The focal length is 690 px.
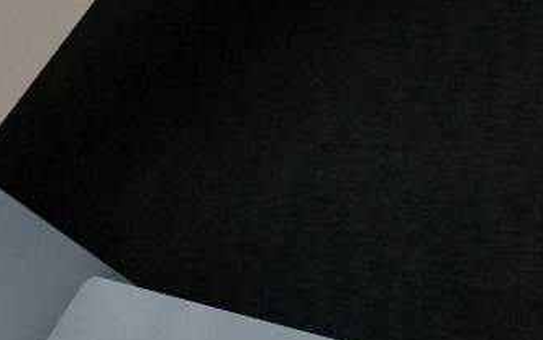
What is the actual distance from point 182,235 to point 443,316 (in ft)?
4.015

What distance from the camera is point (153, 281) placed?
258.5 centimetres

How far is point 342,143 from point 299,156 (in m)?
0.184

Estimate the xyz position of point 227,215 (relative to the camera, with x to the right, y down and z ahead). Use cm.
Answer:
(-16.3, 17.3, 256.9)

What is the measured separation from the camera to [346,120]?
8.197 ft

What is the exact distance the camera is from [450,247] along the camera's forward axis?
6.087 feet

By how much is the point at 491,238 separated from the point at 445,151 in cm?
39.2

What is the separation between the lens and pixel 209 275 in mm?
2411

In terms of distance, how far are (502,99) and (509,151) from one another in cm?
22.4

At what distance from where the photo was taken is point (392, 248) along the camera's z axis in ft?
6.485

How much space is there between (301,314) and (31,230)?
3.117ft

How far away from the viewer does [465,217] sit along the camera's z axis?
189.0 centimetres

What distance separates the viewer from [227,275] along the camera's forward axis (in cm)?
235.2

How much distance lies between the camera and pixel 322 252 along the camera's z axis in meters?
2.144

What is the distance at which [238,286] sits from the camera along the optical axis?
7.474 ft

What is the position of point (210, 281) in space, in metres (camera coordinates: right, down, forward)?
(-0.209, 0.388, 2.382)

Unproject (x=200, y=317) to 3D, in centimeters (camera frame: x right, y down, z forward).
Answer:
(-11.3, 23.8, 110.0)
